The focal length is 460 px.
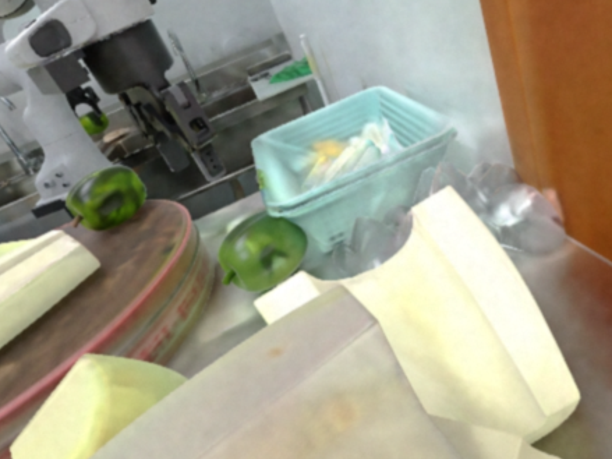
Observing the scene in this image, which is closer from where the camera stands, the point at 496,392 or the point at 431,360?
the point at 496,392

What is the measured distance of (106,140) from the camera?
2024 millimetres

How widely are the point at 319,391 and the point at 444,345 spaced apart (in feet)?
0.506

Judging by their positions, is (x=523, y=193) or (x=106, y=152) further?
(x=106, y=152)

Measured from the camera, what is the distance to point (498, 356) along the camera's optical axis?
11.87 inches

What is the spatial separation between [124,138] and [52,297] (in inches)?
65.21

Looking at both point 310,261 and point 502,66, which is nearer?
point 502,66

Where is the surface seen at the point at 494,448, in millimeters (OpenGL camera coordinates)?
(89, -102, -215)

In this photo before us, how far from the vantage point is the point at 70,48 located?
40.5 centimetres

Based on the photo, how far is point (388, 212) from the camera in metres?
0.502

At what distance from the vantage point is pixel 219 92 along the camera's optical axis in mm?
2095

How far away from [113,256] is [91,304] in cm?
10.9

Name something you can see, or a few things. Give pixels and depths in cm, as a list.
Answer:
- light teal basket (297, 148): 79.6 cm

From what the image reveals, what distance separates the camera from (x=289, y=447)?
0.660 ft

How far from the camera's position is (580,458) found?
269 mm

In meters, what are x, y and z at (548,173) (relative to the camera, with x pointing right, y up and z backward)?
(0.247, 0.056, -0.443)

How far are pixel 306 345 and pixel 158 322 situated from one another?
0.321 metres

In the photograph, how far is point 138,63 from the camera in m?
0.436
